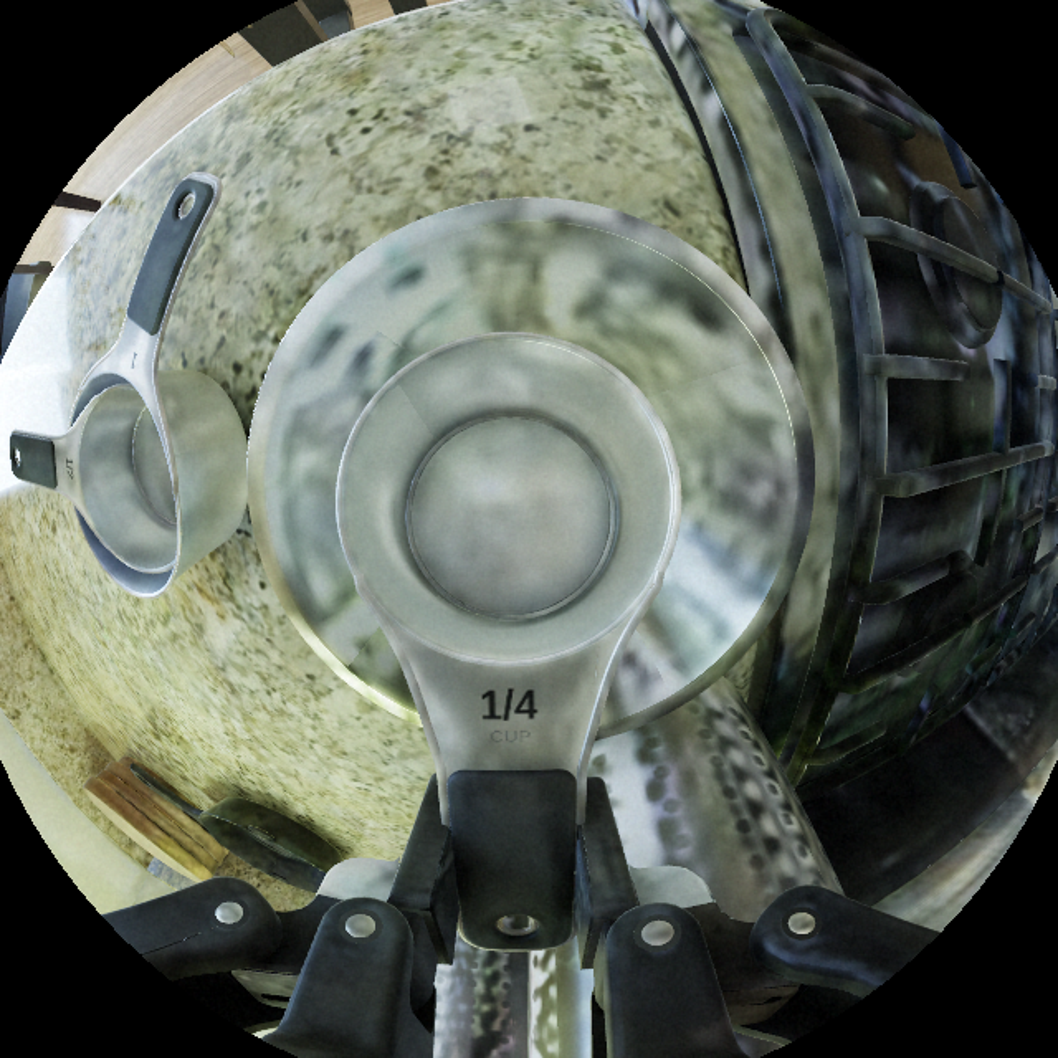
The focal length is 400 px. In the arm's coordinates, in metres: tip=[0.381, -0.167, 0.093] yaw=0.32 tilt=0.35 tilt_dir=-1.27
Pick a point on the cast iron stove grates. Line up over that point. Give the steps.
Cast iron stove grates: at (875, 447)
Spot straight below the gripper: (521, 662)
Offset right in the image: about 0.126 m
Offset up in the image: about 0.074 m
Image right, in the arm's axes = (cos(yaw), sin(yaw)) = (cos(0.32), sin(0.32)) = (0.949, 0.315)
Image up, in the arm's axes = (-sin(yaw), cos(yaw)) = (-0.315, 0.949)
Move = offset right * image right + offset up * image up = 0.126 * (0.949, 0.315) + 0.074 * (-0.315, 0.949) = (0.096, 0.110) m
New position = tip + move = (0.381, -0.167) + (0.096, 0.110) = (0.477, -0.057) m
Distance to move = sqrt(0.096^2 + 0.110^2) = 0.146 m
Lined up before moving (within 0.02 m)? 0.146 >= 0.02, so no
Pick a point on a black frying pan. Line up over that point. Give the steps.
Black frying pan: at (235, 829)
Spot straight below the gripper: (521, 662)
Offset right in the image: about -0.298 m
Offset up in the image: about -0.287 m
Image right, in the arm's axes = (cos(yaw), sin(yaw)) = (cos(0.32), sin(0.32)) = (0.949, 0.315)
Image up, in the arm's axes = (-sin(yaw), cos(yaw)) = (-0.315, 0.949)
Move = offset right * image right + offset up * image up = -0.298 * (0.949, 0.315) + (-0.287) * (-0.315, 0.949) = (-0.192, -0.366) m
New position = tip + move = (0.381, -0.167) + (-0.192, -0.366) = (0.189, -0.533) m
Distance to move = sqrt((-0.192)^2 + (-0.366)^2) = 0.413 m
Lined up before moving (within 0.02 m)? 0.413 >= 0.02, so no
